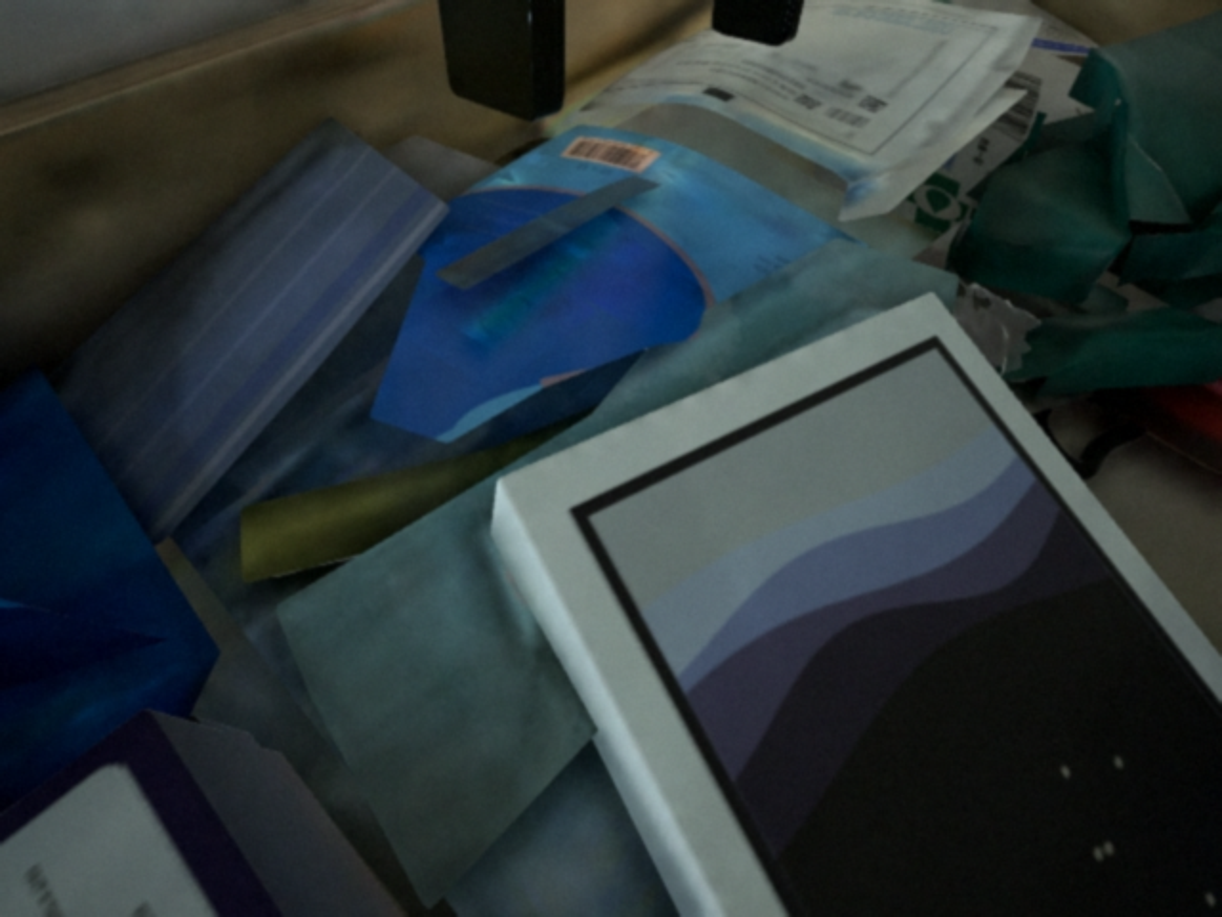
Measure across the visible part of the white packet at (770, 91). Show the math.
Real size ≈ 13.4 cm
Endpoints: (599, 91), (994, 91)
Apparent size = 994 − 599 = 395 px
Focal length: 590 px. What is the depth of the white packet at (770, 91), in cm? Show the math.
Depth = focal length × real size / apparent size = 590 × 13.4 / 395 = 20.0 cm
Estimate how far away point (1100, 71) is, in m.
0.186
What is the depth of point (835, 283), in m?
0.135
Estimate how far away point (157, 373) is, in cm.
14.2
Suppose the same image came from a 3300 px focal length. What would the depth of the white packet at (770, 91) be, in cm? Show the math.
Depth = focal length × real size / apparent size = 3300 × 13.4 / 395 = 111.9 cm
